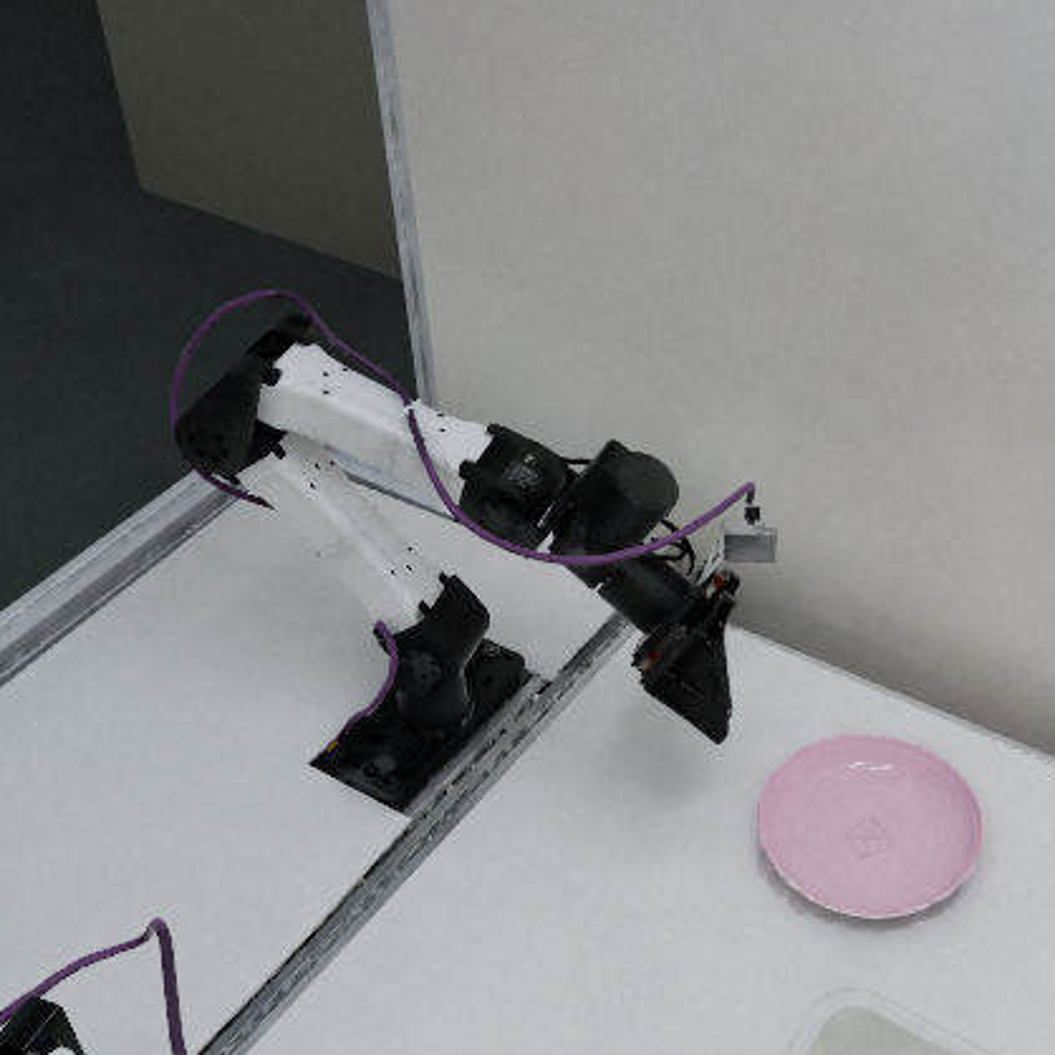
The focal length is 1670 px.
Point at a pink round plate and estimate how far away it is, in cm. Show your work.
Pixel: (861, 826)
Endpoints: (757, 826), (984, 826)
Span in the image = 984 − 757 = 227 px
True span ≈ 19.8 cm
Depth = focal length × true span ÷ span in the image = 1670 × 19.8 ÷ 227 = 145.7 cm
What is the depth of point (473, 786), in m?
1.547
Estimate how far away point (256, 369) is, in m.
1.310
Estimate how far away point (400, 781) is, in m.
1.490
